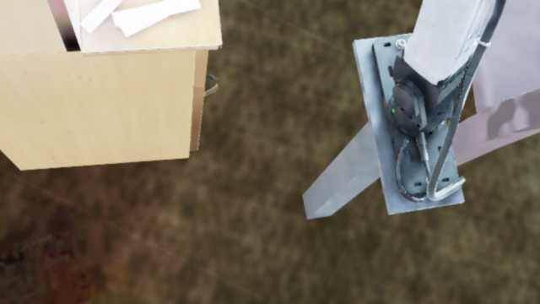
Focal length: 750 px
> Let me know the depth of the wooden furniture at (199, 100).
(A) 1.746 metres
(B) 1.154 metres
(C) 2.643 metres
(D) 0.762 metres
B
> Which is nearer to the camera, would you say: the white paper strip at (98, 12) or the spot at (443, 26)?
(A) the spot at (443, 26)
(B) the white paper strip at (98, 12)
A
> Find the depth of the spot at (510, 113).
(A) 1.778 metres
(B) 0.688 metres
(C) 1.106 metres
C
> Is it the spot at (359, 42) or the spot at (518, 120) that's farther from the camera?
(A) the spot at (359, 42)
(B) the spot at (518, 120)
B
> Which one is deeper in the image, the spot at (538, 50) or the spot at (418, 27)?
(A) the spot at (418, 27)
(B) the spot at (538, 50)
B
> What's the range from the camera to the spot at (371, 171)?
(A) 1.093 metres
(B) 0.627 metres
A
